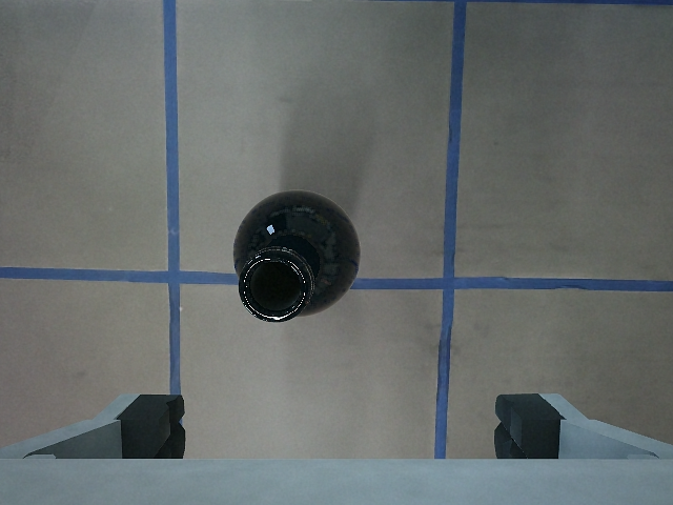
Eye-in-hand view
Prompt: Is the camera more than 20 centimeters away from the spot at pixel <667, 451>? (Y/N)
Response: N

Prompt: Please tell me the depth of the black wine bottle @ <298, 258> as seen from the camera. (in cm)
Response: ~17.8 centimeters

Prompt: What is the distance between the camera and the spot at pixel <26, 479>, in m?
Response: ~0.067 meters

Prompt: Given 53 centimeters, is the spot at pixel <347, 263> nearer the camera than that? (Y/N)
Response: Y

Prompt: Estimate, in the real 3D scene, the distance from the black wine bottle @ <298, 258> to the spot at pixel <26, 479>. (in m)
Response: ~0.118 meters

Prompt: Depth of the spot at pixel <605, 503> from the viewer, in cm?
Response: ~6.1 centimeters

